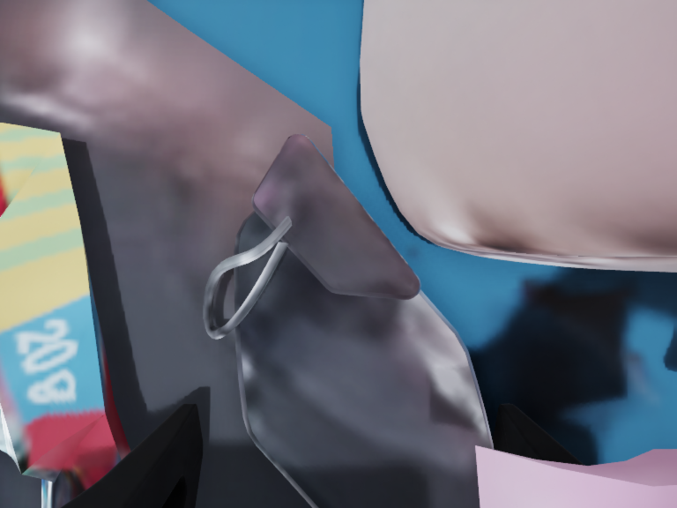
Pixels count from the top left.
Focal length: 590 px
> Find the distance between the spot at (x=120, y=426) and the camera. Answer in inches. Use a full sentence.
The depth of the spot at (x=120, y=426) is 5.4 inches.
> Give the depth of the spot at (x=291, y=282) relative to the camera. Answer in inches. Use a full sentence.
The z-distance from the camera to the spot at (x=291, y=282) is 5.0 inches.
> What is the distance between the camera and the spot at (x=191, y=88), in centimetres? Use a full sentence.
The z-distance from the camera to the spot at (x=191, y=88) is 15.5 centimetres.
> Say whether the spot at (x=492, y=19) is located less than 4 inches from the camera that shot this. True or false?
true
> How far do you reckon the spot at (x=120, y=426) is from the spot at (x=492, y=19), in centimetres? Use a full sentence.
In the real scene, the spot at (x=120, y=426) and the spot at (x=492, y=19) are separated by 11.8 centimetres, point to point.
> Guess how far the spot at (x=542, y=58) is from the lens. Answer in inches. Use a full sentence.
Looking through the camera, the spot at (x=542, y=58) is about 2.4 inches away.
